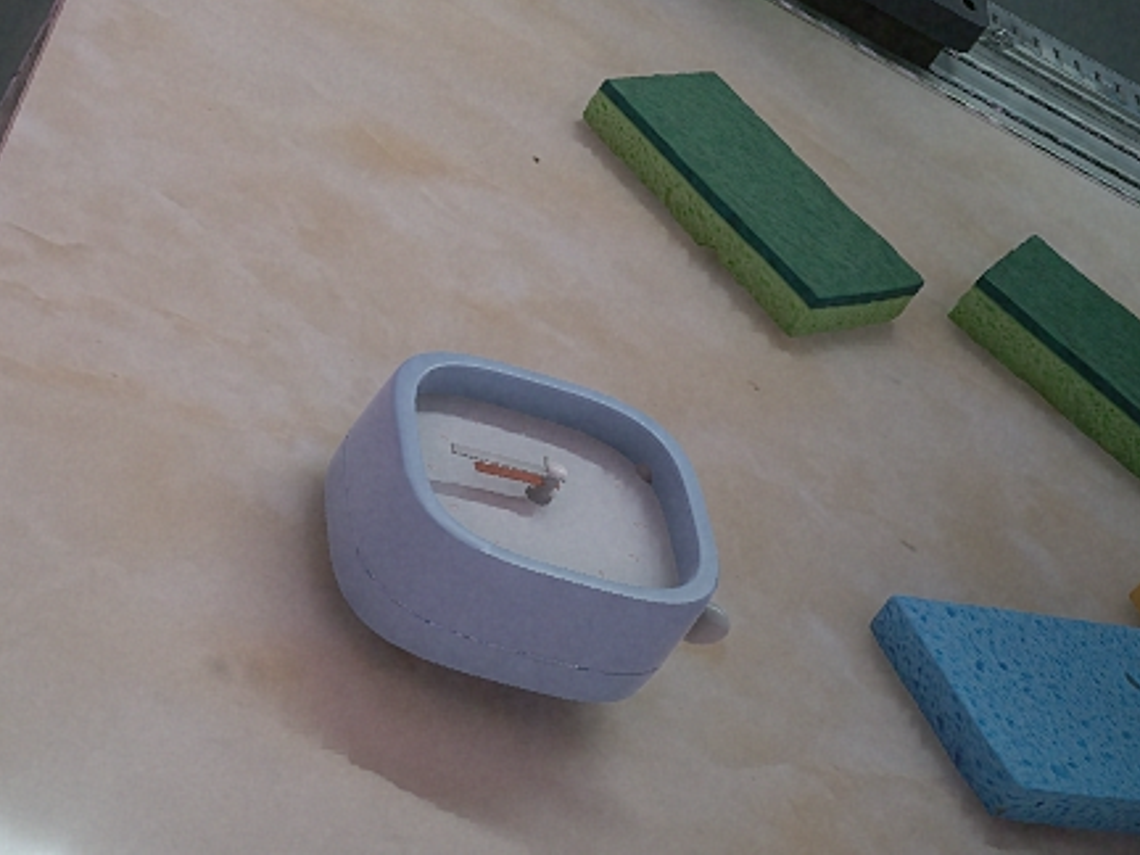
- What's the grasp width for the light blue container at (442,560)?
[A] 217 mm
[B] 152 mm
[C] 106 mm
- [C]
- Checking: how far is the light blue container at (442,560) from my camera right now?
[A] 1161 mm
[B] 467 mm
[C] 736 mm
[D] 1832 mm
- [C]
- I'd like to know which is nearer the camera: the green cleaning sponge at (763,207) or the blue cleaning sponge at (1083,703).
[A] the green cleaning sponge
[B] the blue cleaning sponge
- [B]
